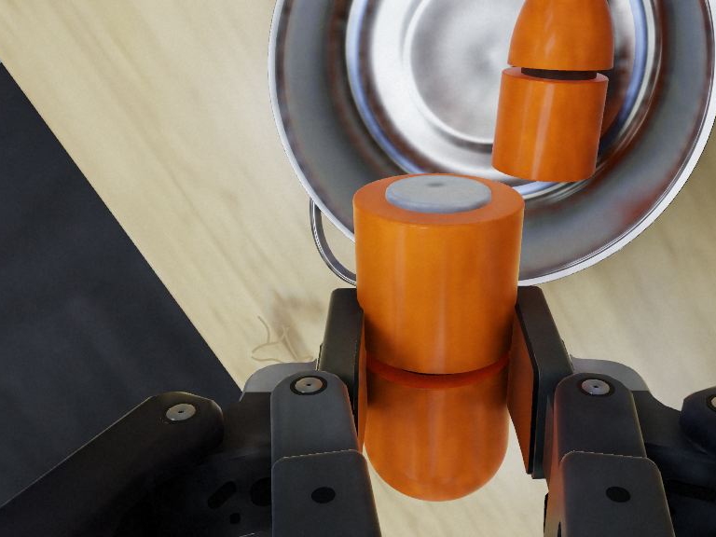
| closest between the point at (464, 493) and the point at (607, 277) | the point at (464, 493) |
| closer to viewer the point at (166, 331) vs the point at (338, 258) | the point at (338, 258) |
| distant one of the point at (66, 193), the point at (676, 344) | the point at (66, 193) |
| depth reading for the point at (386, 206) | 139 mm |
| distance from the point at (66, 193) to the point at (676, 344) | 1161 mm |
| Euclidean distance the point at (607, 277) to the point at (386, 206) | 160 mm |
